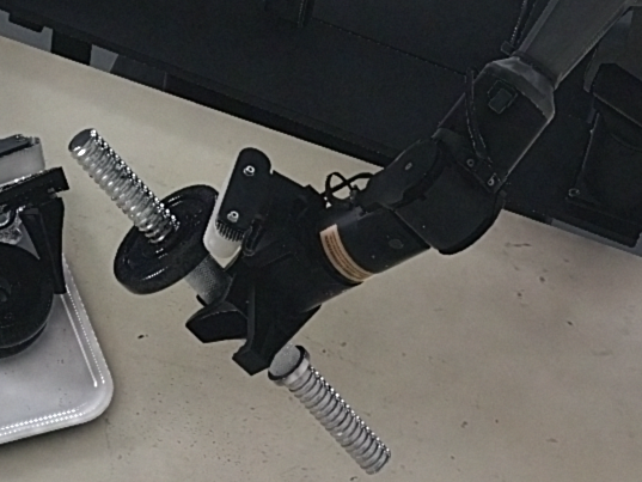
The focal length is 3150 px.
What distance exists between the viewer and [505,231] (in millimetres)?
2558

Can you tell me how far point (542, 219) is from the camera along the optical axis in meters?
3.22

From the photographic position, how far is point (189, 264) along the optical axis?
2.17 metres

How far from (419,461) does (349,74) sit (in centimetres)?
35.0

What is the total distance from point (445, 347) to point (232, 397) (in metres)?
0.18

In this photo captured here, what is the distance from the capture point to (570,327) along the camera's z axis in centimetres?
251.3

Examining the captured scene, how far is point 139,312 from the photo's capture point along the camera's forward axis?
2469mm

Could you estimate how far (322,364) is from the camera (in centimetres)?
246.3

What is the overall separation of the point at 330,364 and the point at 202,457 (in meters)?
0.14

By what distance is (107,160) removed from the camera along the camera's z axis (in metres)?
2.16

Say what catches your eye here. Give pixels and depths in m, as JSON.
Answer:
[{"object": "silver dumbbell bar", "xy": [325, 403], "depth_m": 2.282}]

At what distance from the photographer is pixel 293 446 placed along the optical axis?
7.930 feet

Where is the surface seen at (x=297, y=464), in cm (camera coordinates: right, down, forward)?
(-1.8, 17.1, 240.8)

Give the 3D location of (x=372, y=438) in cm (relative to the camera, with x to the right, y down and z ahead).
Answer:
(3.8, 14.5, 231.0)

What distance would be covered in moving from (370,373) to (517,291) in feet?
0.49
